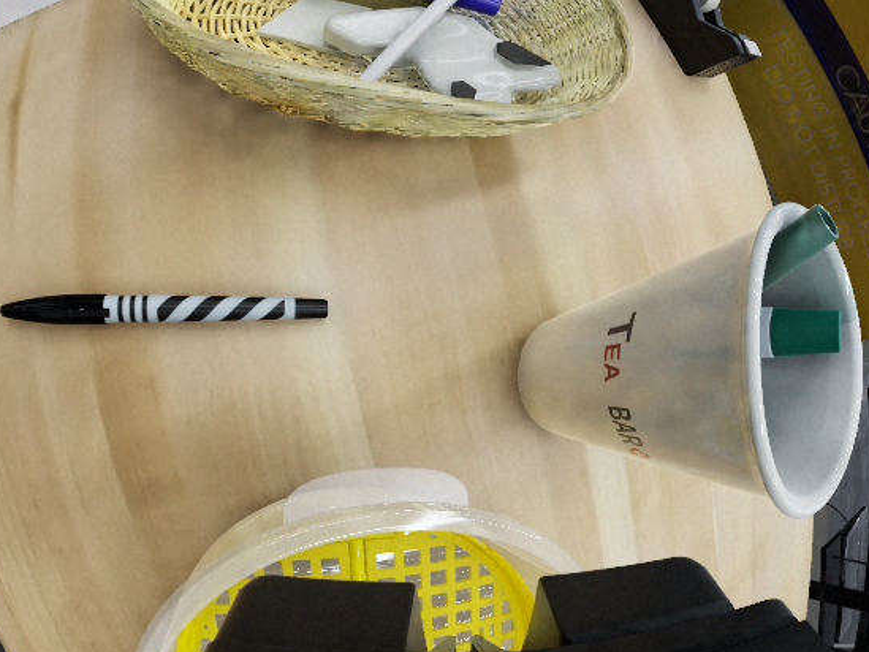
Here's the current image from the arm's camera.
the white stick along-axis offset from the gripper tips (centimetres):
9.5
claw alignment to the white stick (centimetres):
0.5 left, then 24.0 up
